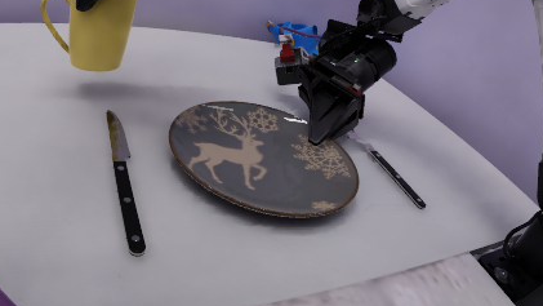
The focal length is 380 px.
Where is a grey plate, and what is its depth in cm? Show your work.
Location: (214, 153)
Endpoints: (169, 127), (358, 190)
Span in the image = sqrt((358 - 169)**2 + (190 - 127)**2) = 199 px
Actual span ~ 21.3 cm
Distance from the camera = focal length * actual span / span in the image = 380 * 21.3 / 199 = 40.7 cm
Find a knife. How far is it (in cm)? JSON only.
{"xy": [130, 222], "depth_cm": 29.3}
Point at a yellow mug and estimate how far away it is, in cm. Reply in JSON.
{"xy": [90, 38], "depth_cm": 38.9}
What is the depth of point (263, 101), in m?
0.579
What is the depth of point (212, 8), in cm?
88.1
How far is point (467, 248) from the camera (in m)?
0.405
